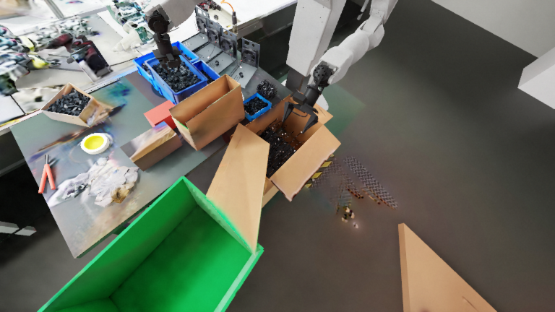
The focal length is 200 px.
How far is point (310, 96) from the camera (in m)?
0.74
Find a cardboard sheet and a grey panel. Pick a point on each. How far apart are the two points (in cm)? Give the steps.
Cardboard sheet: at (243, 170), depth ~ 92.4 cm
Grey panel: at (213, 32), depth ~ 123.2 cm
Difference in the image plane ~ 85.5 cm
Depth difference = 123.2 - 92.4 = 30.8 cm
Total distance = sqrt(difference in the image plane**2 + depth difference**2) = sqrt(85.5**2 + 30.8**2) = 90.9 cm
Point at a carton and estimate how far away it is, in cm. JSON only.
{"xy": [145, 156], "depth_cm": 83.4}
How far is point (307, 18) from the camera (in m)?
1.01
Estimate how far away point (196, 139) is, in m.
0.90
